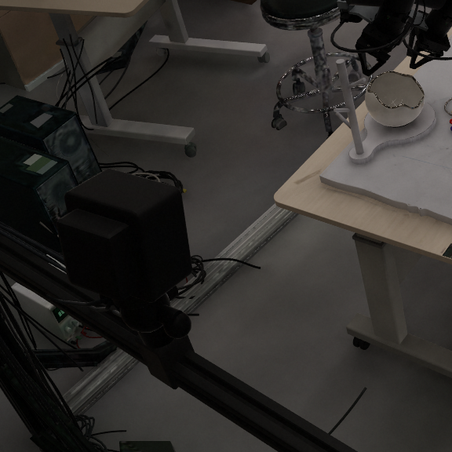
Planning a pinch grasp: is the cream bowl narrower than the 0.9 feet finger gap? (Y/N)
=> Y
